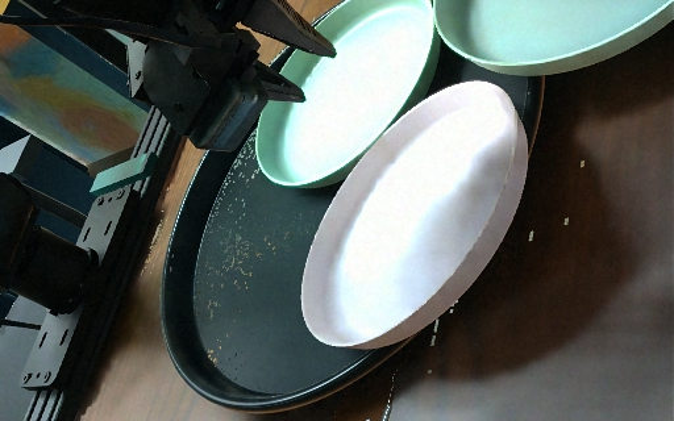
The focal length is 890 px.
**Question:** camera to the pale pink plate seen at (x=439, y=201) distance pls
**Answer:** 54.0 centimeters

**Question:** camera to the spot at pixel (x=141, y=387) distance pls
**Answer:** 71.7 centimeters

**Question:** camera to the spot at pixel (x=269, y=419) distance pls
**Answer:** 58.5 centimeters

**Question:** camera to the spot at pixel (x=11, y=21) distance pls
**Answer:** 34.5 centimeters

**Question:** camera to the spot at pixel (x=600, y=345) distance pls
**Answer:** 43.5 centimeters

**Question:** camera to the spot at pixel (x=610, y=258) distance pls
**Answer:** 45.6 centimeters

**Question:** Of the spot at pixel (x=541, y=154) and the spot at pixel (x=332, y=23), which is a longer way from the camera?
**Answer:** the spot at pixel (x=332, y=23)

